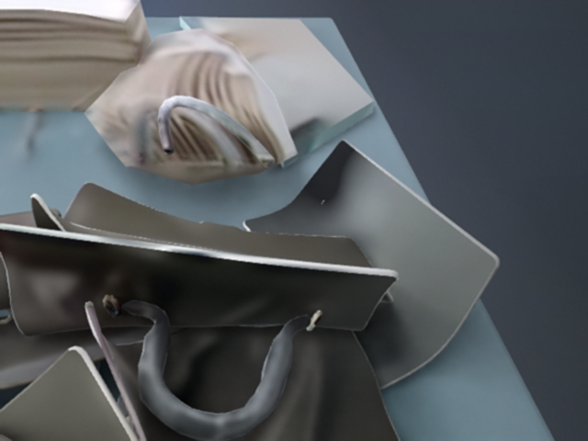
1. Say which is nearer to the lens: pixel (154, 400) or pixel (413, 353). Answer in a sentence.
It's pixel (154, 400).
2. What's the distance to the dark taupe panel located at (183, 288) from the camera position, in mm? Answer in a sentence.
The camera is 442 millimeters from the dark taupe panel located at (183, 288).
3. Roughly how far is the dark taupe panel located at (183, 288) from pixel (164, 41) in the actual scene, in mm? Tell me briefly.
649 millimeters
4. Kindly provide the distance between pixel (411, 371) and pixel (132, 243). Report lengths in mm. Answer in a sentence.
That's roughly 269 millimeters.
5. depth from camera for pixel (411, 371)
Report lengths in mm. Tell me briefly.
541 millimeters, roughly.
